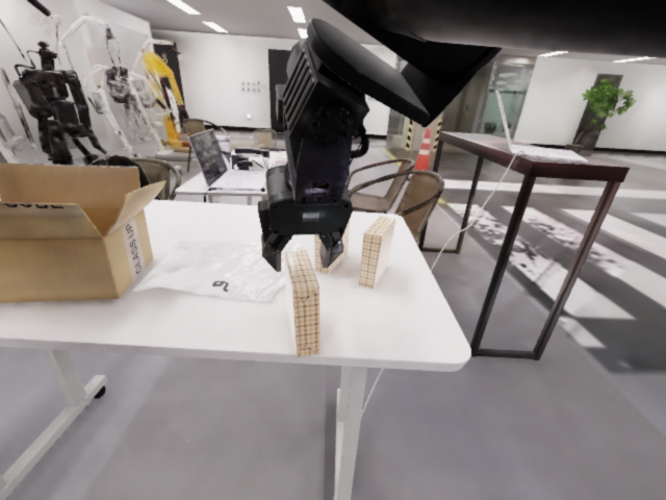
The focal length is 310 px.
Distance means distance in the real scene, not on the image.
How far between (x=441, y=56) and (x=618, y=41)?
0.137 m

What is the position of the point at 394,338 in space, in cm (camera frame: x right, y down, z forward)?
(8.7, 12.3, 42.7)

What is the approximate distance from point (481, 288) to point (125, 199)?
2106 millimetres

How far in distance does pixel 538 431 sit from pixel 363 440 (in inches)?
26.41

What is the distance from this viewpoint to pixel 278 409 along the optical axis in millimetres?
1189

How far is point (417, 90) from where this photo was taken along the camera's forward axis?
0.784 feet

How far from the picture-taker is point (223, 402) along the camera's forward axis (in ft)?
3.961

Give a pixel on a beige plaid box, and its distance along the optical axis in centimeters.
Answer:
(302, 313), 35.7 centimeters

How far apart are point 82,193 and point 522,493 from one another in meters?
1.417

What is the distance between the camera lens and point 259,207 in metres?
0.316

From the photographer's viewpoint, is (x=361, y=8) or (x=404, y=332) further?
(x=404, y=332)

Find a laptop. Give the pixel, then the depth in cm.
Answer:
(213, 169), 154.4 cm

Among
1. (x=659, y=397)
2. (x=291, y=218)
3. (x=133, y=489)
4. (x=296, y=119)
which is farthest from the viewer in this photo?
(x=659, y=397)

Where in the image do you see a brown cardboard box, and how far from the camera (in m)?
(36, 256), 0.434 m

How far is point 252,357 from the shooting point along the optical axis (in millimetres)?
399

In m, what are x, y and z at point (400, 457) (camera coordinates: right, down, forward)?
(0.230, 0.711, 1.045)

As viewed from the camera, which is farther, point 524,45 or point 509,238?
point 509,238

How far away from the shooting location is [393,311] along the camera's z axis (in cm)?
48.2

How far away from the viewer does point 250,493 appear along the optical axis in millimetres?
936

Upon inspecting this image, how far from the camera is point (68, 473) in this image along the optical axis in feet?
3.171
